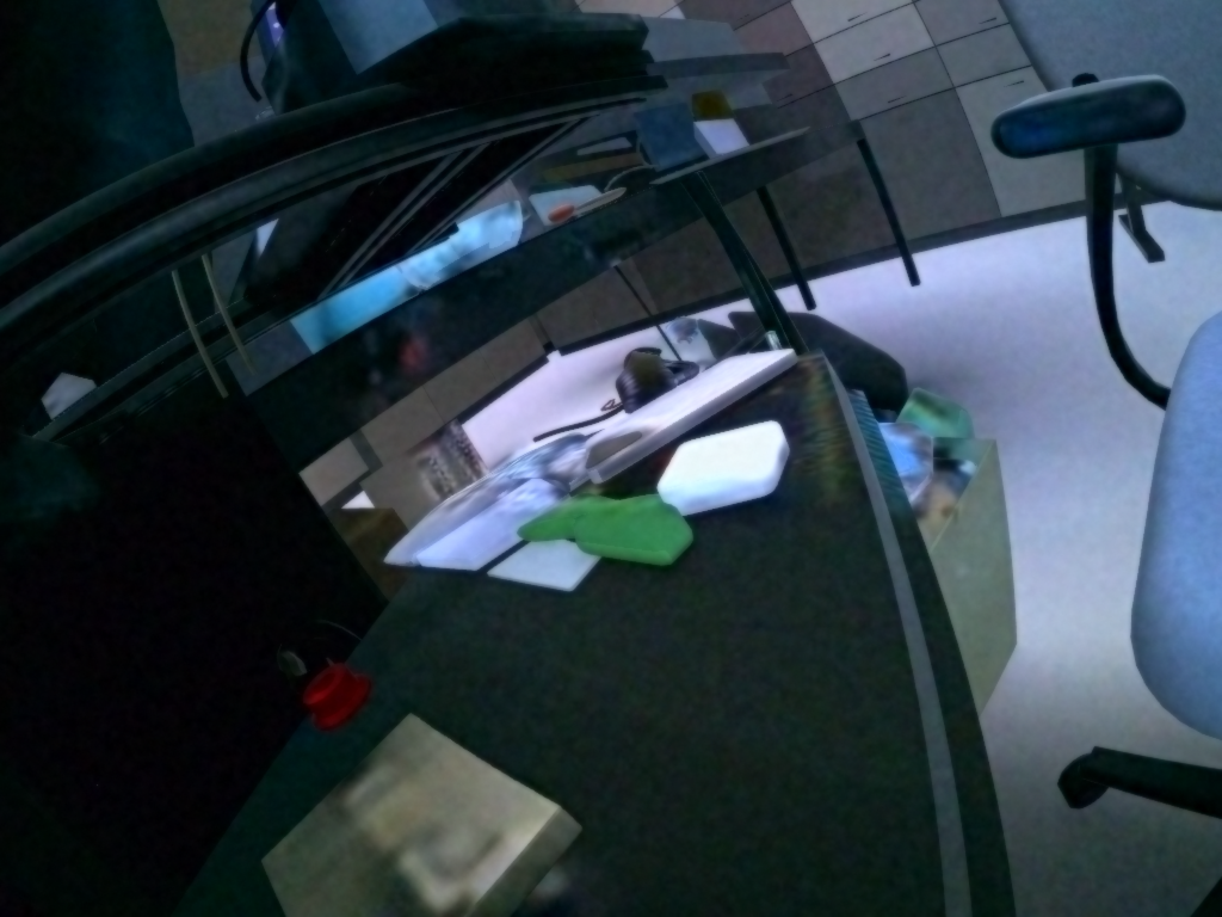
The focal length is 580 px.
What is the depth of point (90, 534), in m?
0.215
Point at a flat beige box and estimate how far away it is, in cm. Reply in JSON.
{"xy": [433, 805], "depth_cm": 13.1}
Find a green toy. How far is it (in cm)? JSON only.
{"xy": [654, 536], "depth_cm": 20.7}
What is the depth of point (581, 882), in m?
0.106
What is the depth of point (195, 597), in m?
0.254
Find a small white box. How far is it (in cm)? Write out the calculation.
Location: (711, 472)
Edges: (657, 485), (788, 453)
Apparent span = √((788 − 657)² + (485 − 453)²) = 135 px
Real span ≈ 5.5 cm
Distance = focal length × real span ÷ apparent span = 580 × 5.5 ÷ 135 = 23.6 cm
